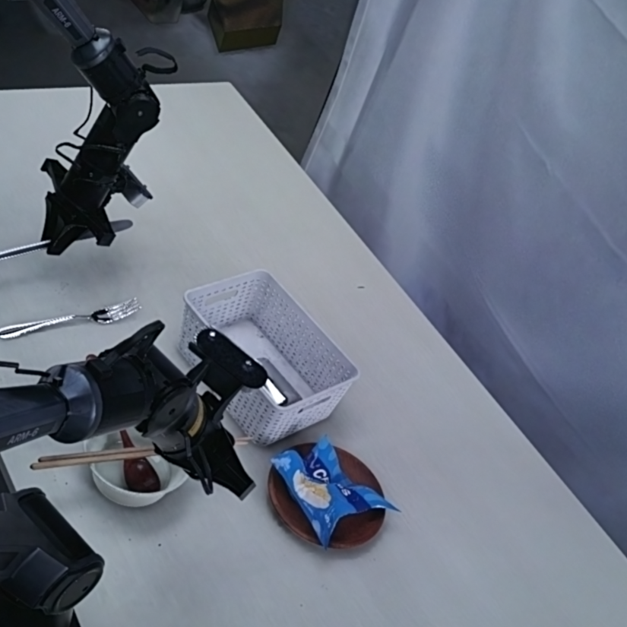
Looking at this photo, what's the depth of the silver fork located at x=97, y=315?
Answer:
About 122.3 cm.
Please tell me the depth of the white basket located at x=254, y=345 as seen from the camera.
Answer:
The white basket located at x=254, y=345 sits about 128.0 cm away.
From the camera, how far is the spot at pixel x=77, y=498?
Answer:
I'd say 101.8 cm.
Roughly how far is the white basket located at x=254, y=345 from the silver fork located at x=97, y=315 in the actual scene?
Answer:
Best guess: 22.0 cm.
what depth is the spot at pixel x=518, y=571 at
Answer:
The camera is 114.9 cm from the spot at pixel x=518, y=571.
In terms of depth, which comes first from the camera: the spot at pixel x=159, y=385 or the spot at pixel x=114, y=254?
Answer:
The spot at pixel x=159, y=385, it seems.
How far is it from the spot at pixel x=27, y=332 over to the spot at pixel x=159, y=385?
Answer:
My estimate is 53.0 cm.
In this picture, how far from the camera is the spot at pixel x=234, y=188?
Answer:
Somewhere near 153.6 cm.
